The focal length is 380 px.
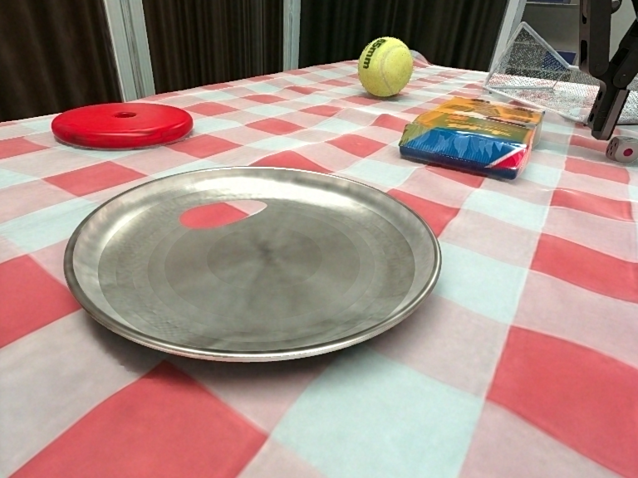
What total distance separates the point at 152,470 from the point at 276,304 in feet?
0.197

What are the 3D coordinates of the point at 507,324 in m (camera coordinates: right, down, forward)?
(0.066, 0.030, 0.134)

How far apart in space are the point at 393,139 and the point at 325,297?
0.216 meters

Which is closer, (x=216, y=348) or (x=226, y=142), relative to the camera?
(x=216, y=348)

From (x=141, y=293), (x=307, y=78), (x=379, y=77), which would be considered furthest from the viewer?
(x=307, y=78)

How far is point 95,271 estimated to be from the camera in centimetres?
13.2

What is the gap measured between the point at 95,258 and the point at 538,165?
294 mm

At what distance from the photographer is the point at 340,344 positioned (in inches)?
3.92

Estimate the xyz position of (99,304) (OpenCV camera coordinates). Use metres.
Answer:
(-0.067, 0.020, 0.115)

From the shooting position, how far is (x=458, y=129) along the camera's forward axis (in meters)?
0.268

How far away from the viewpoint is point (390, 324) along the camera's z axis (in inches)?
4.23

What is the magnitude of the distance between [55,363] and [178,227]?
77 millimetres

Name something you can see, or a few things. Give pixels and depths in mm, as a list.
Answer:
- small white die [624, 143]: 297 mm
- snack package [498, 130]: 271 mm
- yellow tennis ball [379, 62]: 437 mm
- red round disc [121, 130]: 258 mm
- wire mesh holder [527, 28]: 531 mm
- silver metal plate [147, 275]: 142 mm

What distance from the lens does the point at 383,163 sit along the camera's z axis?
0.269 metres

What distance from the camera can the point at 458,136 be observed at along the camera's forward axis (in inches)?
10.18

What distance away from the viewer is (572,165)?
0.954ft

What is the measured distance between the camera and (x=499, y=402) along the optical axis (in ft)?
0.334

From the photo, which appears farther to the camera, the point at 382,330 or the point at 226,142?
the point at 226,142
